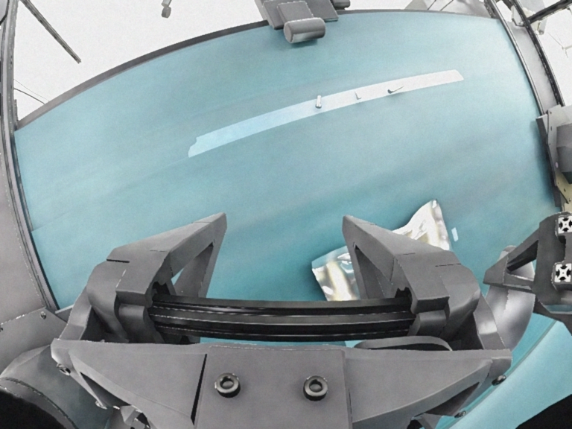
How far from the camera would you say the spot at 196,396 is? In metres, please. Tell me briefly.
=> From the viewpoint of this photo, the spot at 196,396 is 0.047 m away.
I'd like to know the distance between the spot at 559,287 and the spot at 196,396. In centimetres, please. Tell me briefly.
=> The estimated distance from the spot at 196,396 to the spot at 559,287 is 17.8 cm.
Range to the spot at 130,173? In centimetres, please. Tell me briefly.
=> The range from the camera to the spot at 130,173 is 25.4 cm.
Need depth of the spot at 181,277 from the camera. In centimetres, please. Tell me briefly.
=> The spot at 181,277 appears at a camera distance of 13.5 cm.
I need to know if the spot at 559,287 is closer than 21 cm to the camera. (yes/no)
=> yes
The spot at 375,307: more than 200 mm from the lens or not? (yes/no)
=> no
